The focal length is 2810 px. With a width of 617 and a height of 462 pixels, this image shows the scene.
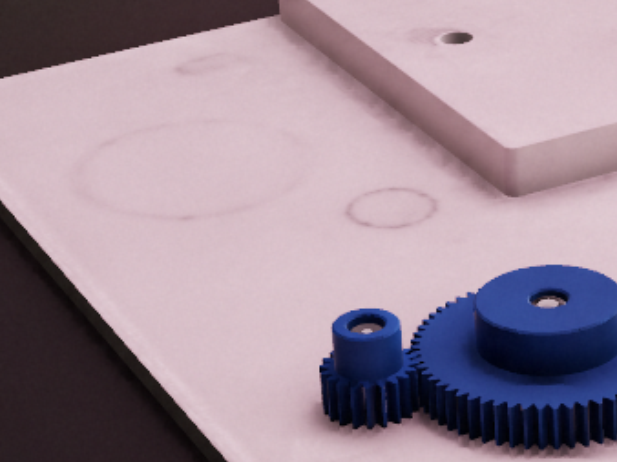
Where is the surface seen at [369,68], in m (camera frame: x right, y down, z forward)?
(0.017, -0.045, 0.779)

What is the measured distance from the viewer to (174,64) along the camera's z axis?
810 mm

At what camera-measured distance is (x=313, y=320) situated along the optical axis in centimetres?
65.9

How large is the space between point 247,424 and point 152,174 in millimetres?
140

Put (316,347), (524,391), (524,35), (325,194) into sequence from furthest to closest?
(524,35) > (325,194) > (316,347) > (524,391)

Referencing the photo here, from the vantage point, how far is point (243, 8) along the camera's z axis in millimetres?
864

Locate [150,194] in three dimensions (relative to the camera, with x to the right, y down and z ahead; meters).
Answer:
(-0.041, -0.009, 0.730)

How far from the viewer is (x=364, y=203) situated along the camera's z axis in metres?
0.72

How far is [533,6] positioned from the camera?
793 millimetres

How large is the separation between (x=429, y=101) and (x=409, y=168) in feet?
0.07

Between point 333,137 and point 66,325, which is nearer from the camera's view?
point 66,325

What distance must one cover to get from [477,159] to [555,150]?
2.3cm

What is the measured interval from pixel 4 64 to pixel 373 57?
0.12m

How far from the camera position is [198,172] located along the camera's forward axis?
74.1 centimetres

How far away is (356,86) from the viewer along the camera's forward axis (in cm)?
78.5

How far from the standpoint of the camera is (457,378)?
608 millimetres

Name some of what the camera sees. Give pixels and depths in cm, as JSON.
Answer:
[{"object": "small blue gear", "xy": [355, 388], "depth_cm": 60.7}, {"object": "large blue round gear", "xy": [550, 353], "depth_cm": 60.3}]

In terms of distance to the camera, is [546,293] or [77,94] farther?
[77,94]
